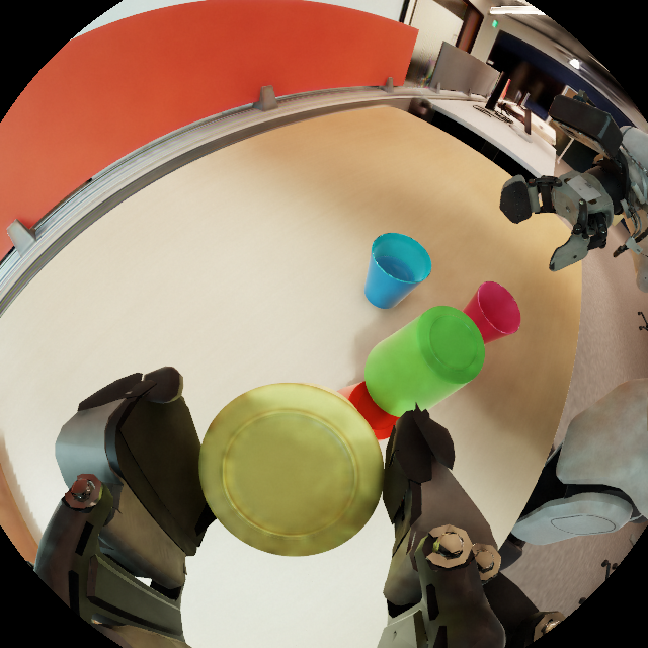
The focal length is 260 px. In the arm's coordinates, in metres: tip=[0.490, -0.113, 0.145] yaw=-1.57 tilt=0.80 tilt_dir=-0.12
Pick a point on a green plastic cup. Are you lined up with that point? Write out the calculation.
Green plastic cup: at (436, 355)
Where the gripper would land if it went straight down: (293, 436)
Gap right in the image ≈ 0.082 m
Gap up in the image ≈ 0.040 m
Image right, in the arm's axes = (cos(yaw), sin(yaw)) = (cos(-1.57), sin(-1.57)) = (0.001, -1.000)
Image up, in the arm's axes = (-sin(yaw), cos(yaw)) = (1.000, 0.001)
Move = gap right * image right + gap up * image up = 0.082 * (0.001, -1.000) + 0.040 * (1.000, 0.001) = (0.040, -0.082) m
Target = tip + move = (0.490, -0.113) + (0.040, -0.082) = (0.530, -0.195) m
Distance to move = sqrt(0.040^2 + (-0.082)^2) = 0.091 m
Lined up (within 0.02 m)? 0.091 >= 0.02, so no
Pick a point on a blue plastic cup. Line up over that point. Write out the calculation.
Blue plastic cup: at (389, 250)
Where the gripper would land if it went straight down: (293, 436)
Gap right in the image ≈ 0.113 m
Gap up in the image ≈ 0.220 m
Image right, in the arm's axes = (cos(yaw), sin(yaw)) = (cos(-1.57), sin(-1.57)) = (0.001, -1.000)
Image up, in the arm's axes = (-sin(yaw), cos(yaw)) = (1.000, 0.001)
Move = gap right * image right + gap up * image up = 0.113 * (0.001, -1.000) + 0.220 * (1.000, 0.001) = (0.220, -0.113) m
Target = tip + move = (0.490, -0.113) + (0.220, -0.113) = (0.710, -0.226) m
Distance to move = sqrt(0.220^2 + (-0.113)^2) = 0.247 m
Lined up to begin with (within 0.02 m)? 0.247 >= 0.02, so no
